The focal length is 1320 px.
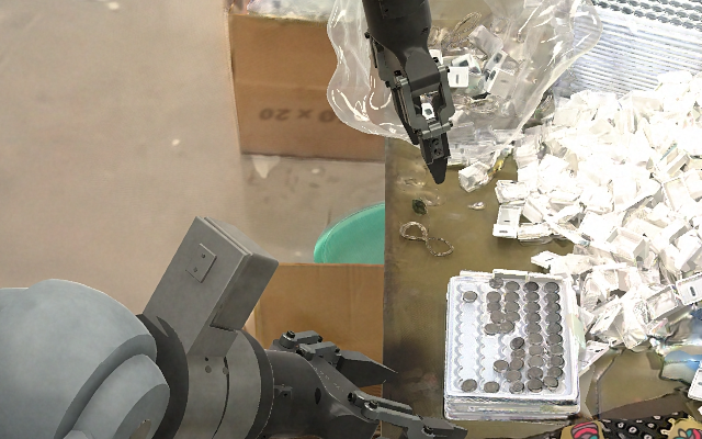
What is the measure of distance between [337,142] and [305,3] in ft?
0.931

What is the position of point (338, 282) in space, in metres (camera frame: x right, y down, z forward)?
(-0.016, 0.082, 1.708)

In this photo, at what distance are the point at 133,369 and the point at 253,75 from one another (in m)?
1.762

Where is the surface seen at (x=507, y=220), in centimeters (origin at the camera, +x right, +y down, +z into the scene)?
(13.2, 0.0, 111.9)

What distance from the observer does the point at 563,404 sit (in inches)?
36.63

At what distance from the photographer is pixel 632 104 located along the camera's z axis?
116.3 centimetres

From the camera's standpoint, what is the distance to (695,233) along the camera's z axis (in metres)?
1.018

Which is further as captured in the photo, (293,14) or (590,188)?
(293,14)

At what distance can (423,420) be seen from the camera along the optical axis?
79.4 cm

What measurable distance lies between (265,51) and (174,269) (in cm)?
167.4

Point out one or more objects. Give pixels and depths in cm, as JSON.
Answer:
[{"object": "white plastic case", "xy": [547, 258], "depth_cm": 106.6}]

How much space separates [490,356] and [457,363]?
26 mm

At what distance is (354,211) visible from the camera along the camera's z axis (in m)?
2.077

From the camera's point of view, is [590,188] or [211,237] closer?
[211,237]

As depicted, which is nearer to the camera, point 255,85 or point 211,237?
point 211,237

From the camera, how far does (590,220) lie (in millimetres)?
1056

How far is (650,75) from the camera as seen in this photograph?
121.9 centimetres

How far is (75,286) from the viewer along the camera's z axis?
0.625 metres
